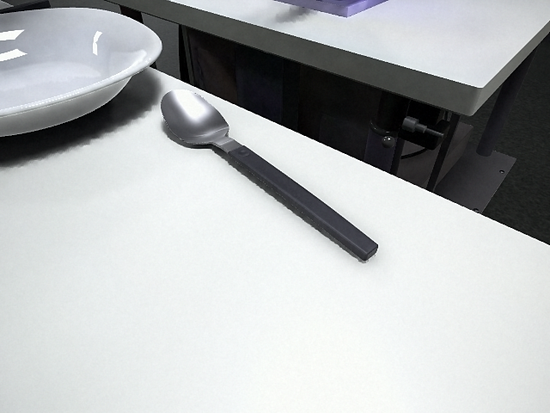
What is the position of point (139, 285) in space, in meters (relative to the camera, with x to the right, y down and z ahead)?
(-0.063, 0.037, 0.177)

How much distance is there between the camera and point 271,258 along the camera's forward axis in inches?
7.47

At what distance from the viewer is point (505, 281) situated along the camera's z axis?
0.180m

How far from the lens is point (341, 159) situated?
25.3 cm

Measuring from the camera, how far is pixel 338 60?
36.0 centimetres

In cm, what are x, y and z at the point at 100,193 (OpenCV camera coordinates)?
(-10.4, -0.8, 22.6)

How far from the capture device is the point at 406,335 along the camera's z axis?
0.522 feet

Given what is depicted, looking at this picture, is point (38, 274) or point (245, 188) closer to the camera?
point (38, 274)

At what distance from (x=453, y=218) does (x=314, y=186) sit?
8.0 centimetres

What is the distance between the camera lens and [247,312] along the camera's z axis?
0.547 feet

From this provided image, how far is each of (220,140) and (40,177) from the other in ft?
0.375

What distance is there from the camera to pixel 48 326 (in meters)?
0.161

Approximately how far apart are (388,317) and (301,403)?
53mm

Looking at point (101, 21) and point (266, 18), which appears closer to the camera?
point (101, 21)

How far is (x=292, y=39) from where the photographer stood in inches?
15.02

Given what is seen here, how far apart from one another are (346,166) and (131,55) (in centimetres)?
20.7

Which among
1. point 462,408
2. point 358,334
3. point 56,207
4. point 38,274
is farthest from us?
point 56,207

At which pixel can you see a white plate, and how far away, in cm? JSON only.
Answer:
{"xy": [76, 46], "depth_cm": 36.4}
